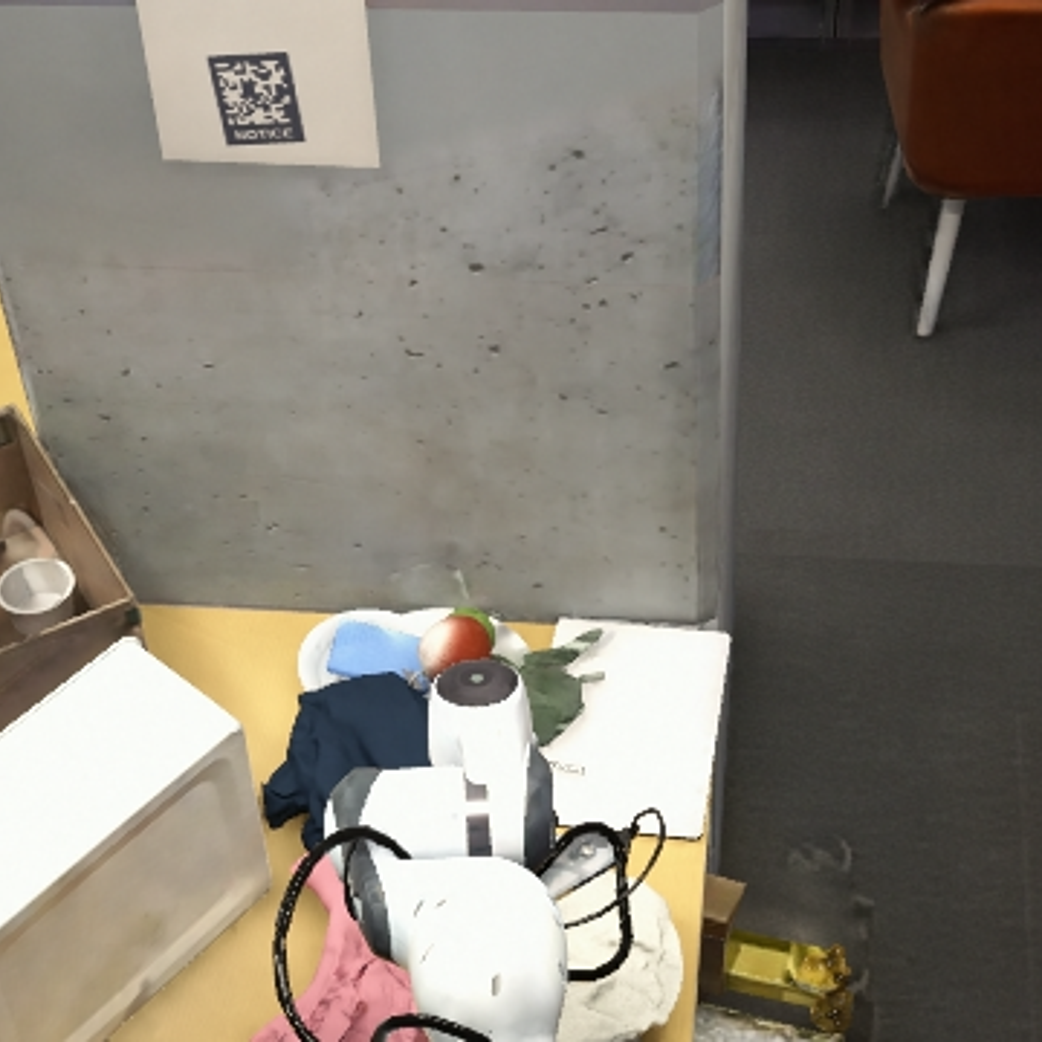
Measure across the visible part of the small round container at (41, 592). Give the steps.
Physical size: about 8.7 cm
Edges: (5, 607), (74, 579)
Size in the image = sqrt((74 - 5)^2 + (607 - 579)^2) = 74 px
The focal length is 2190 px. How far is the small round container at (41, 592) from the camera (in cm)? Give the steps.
Depth = focal length * physical size / size in the image = 2190 * 8.7 / 74 = 257.5 cm
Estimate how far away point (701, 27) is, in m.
1.982
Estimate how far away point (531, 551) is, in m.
2.463
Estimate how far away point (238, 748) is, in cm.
210.2
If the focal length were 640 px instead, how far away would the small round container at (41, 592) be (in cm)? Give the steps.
Depth = focal length * physical size / size in the image = 640 * 8.7 / 74 = 75.2 cm
